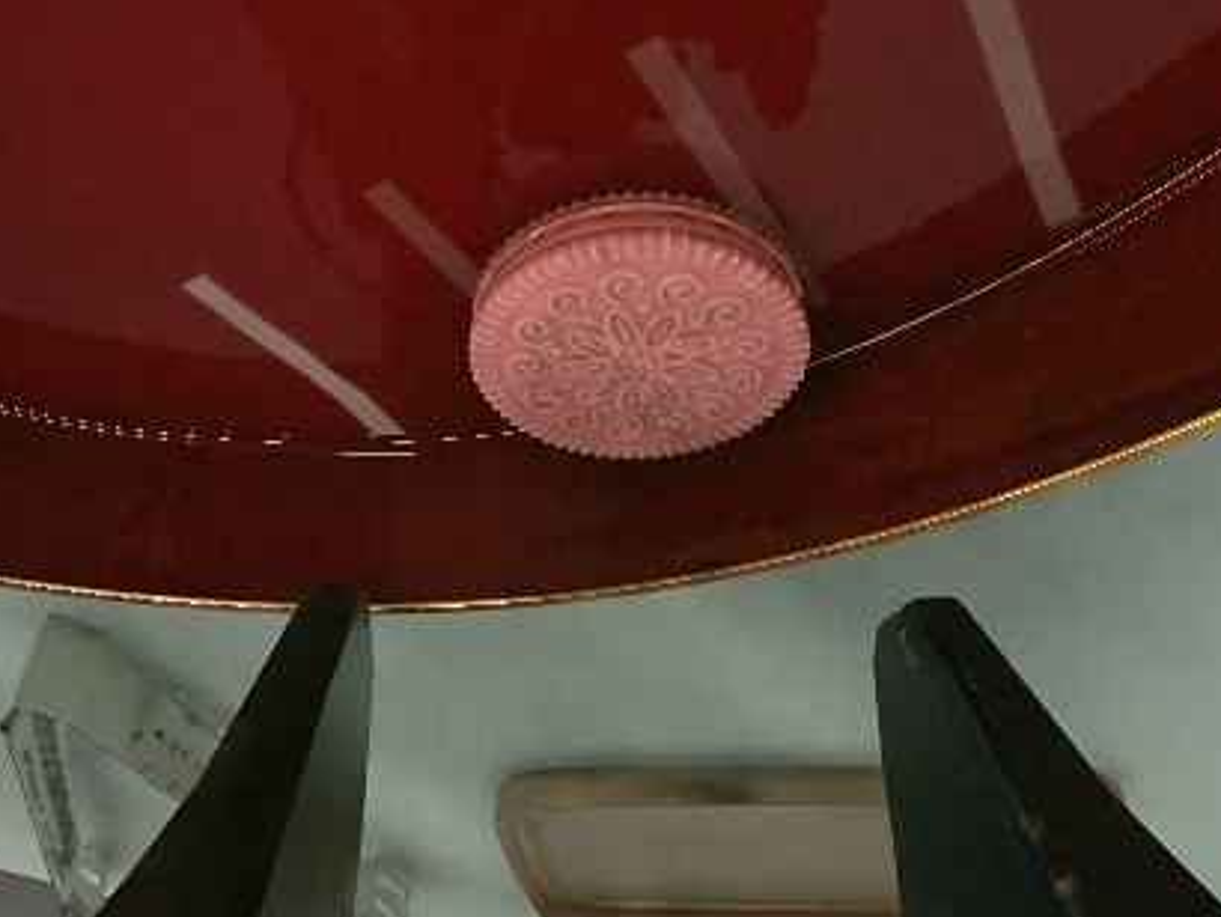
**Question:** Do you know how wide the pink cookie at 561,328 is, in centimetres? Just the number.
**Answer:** 4.1

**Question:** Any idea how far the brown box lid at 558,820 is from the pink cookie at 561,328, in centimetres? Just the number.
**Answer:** 26.8

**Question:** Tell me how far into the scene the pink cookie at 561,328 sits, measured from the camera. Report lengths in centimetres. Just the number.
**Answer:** 12.2

